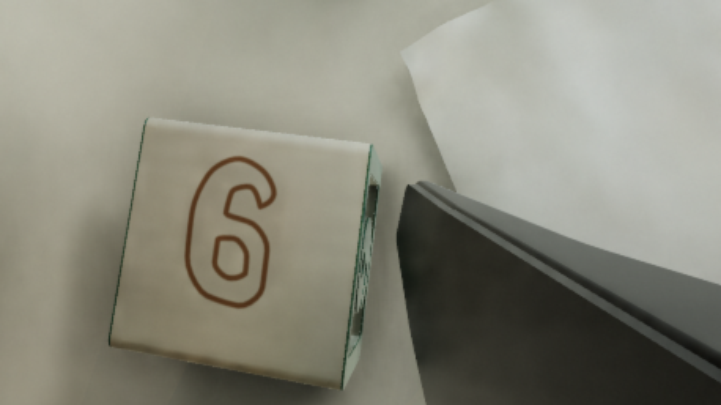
Input: What would you say the width of the number block at (296, 270) is? Roughly is fine.
Output: 0.03 metres.
